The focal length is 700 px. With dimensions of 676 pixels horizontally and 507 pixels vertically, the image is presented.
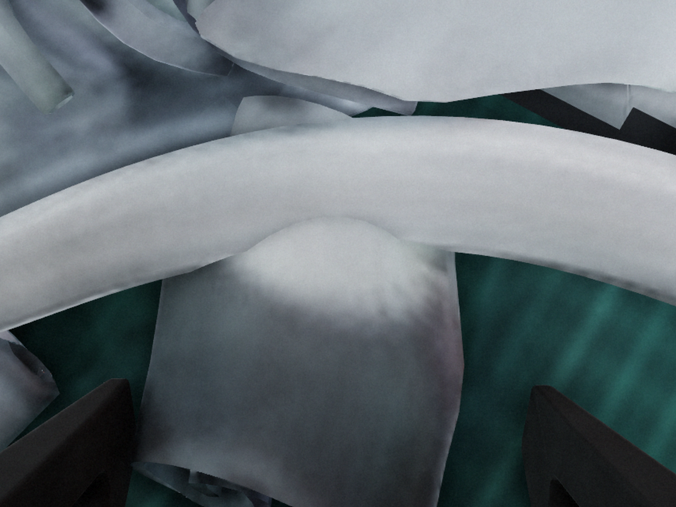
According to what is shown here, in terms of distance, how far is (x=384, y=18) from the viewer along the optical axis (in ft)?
0.30

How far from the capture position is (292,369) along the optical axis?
0.10 meters

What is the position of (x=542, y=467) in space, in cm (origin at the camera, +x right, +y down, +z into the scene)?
(3.1, 3.3, 10.9)

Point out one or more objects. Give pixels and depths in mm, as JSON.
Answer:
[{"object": "long white strip", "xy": [478, 176], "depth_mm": 97}]

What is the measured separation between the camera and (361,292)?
0.317ft

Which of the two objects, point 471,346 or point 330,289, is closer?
point 330,289

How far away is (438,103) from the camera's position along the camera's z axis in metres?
0.15

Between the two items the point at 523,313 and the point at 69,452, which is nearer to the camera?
the point at 69,452

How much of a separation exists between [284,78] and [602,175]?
0.158 feet

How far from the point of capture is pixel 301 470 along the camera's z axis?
9.3cm

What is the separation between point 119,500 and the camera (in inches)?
4.32

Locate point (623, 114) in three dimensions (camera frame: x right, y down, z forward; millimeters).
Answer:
(59, -28, 143)

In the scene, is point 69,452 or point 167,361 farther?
point 167,361

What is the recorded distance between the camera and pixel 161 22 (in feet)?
0.33

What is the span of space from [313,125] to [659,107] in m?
0.08

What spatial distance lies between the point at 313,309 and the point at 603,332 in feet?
0.21

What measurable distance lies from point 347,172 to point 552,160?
1.12 inches

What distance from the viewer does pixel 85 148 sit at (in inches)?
4.71
